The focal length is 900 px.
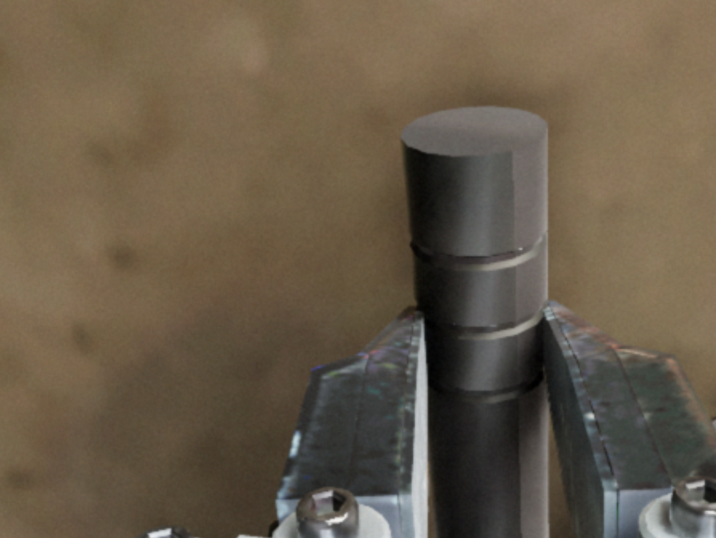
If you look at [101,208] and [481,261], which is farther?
[101,208]

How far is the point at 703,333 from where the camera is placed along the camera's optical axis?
0.545 ft

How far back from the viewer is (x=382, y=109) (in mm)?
151

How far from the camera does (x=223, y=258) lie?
0.167 meters

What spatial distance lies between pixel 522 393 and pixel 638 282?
0.153 feet

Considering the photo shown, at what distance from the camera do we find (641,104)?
147mm

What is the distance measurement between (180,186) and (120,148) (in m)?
0.012

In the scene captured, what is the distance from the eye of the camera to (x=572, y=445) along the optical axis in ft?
0.327

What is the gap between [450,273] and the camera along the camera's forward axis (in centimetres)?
11.9

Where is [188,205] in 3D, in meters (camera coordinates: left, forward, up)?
(0.030, 0.163, 0.011)

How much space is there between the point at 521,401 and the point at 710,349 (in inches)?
2.32

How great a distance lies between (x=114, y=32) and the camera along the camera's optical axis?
14.9 cm

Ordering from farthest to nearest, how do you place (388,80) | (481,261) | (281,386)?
(281,386) > (388,80) > (481,261)

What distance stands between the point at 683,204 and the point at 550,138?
0.027 meters

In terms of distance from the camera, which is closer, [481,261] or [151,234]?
[481,261]

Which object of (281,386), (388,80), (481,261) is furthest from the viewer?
(281,386)

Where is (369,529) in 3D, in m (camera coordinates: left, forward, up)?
(-0.001, 0.074, -0.022)

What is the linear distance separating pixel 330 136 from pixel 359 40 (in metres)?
0.017

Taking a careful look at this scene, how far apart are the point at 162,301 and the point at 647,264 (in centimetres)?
9.1

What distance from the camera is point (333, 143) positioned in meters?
0.155

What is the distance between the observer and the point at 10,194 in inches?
6.48

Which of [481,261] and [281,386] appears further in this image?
[281,386]

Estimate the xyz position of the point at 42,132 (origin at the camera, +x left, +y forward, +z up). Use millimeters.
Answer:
(54, 159, 24)
